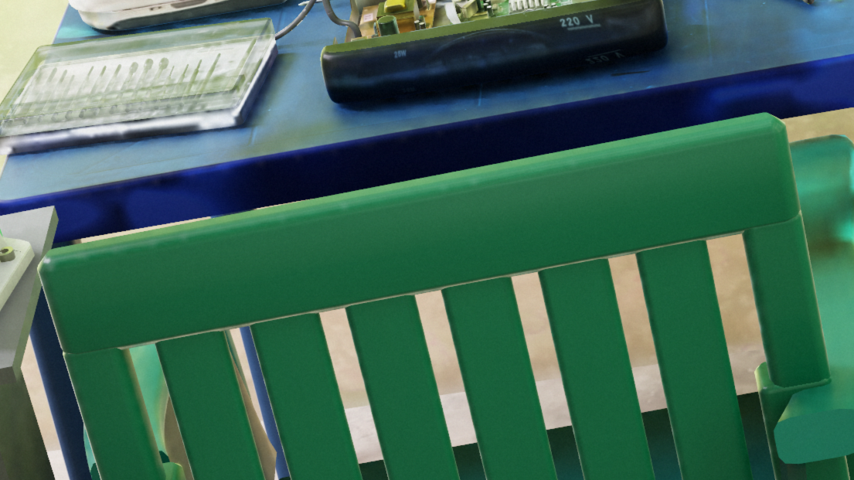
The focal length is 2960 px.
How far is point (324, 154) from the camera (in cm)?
218.2
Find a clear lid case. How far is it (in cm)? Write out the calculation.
Position in the image: (219, 62)
Endpoints: (0, 103), (270, 69)
Size in pixels = √((270 − 0)² + (103 − 69)²) = 272 px
True size ≈ 21.3 cm
Depth = focal length × true size / size in pixels = 2960 × 21.3 / 272 = 231.8 cm
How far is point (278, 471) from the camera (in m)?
3.13
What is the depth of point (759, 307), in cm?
173.6
